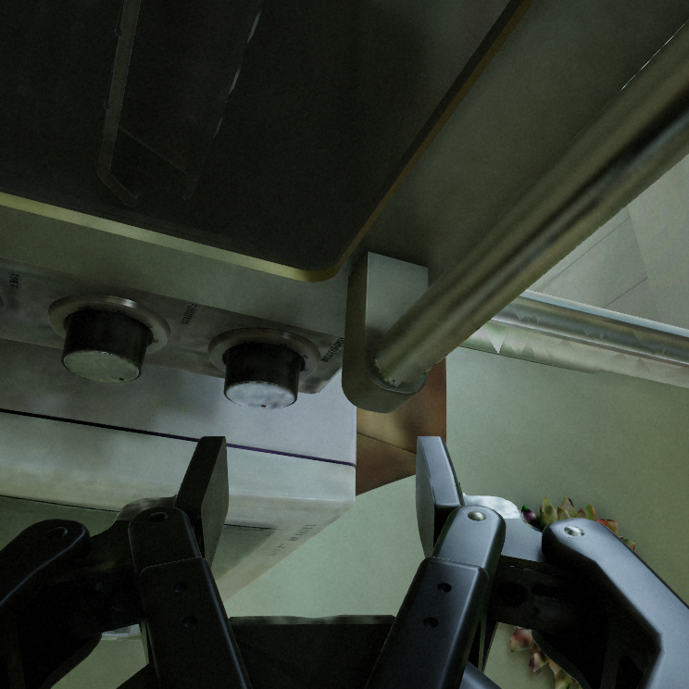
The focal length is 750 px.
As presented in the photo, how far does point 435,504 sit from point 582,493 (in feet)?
3.855

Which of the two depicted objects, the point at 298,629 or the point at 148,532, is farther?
the point at 148,532

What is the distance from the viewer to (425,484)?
0.180m

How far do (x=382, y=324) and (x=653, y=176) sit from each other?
0.102 meters

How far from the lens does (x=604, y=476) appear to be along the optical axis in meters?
1.285

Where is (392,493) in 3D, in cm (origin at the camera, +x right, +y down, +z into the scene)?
(7.2, 22.4, 113.0)

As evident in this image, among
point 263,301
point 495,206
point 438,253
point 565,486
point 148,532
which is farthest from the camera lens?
point 565,486

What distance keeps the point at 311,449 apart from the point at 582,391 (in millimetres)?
1031

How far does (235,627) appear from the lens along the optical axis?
0.126m

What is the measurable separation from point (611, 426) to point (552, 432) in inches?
5.14

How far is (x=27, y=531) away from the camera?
0.148 meters

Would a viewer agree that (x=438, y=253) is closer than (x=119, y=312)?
Yes

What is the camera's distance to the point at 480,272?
0.161m

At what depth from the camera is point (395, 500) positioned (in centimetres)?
112.8

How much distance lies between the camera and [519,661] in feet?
3.578

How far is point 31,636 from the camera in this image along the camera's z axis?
0.498 ft

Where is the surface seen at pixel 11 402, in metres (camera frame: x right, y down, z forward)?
(-0.164, 0.029, 0.369)

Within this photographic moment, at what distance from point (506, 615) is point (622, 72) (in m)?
0.117

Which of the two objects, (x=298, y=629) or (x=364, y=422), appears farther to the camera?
(x=364, y=422)

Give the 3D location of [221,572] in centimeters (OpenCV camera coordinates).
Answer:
(-8.8, 16.4, 54.0)

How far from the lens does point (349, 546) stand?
42.19 inches

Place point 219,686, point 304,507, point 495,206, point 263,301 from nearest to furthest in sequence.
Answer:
point 219,686
point 495,206
point 263,301
point 304,507

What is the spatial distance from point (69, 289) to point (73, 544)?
139mm
